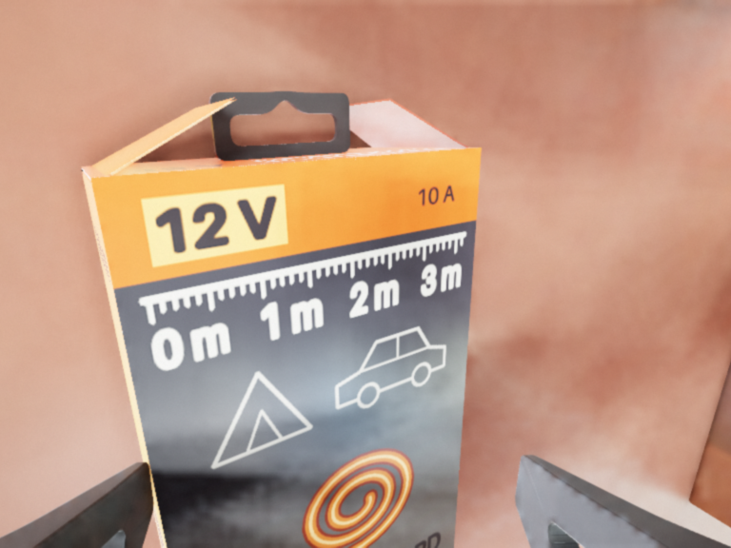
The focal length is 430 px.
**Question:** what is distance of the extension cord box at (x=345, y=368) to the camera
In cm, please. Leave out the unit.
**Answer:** 12.3

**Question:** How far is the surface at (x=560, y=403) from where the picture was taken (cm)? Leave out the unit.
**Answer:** 31.3

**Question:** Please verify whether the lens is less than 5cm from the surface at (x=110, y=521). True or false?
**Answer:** false

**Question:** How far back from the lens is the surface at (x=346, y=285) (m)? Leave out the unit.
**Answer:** 0.116

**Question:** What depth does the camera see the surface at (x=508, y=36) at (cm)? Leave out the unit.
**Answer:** 19.7

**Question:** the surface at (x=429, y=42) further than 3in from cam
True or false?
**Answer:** true

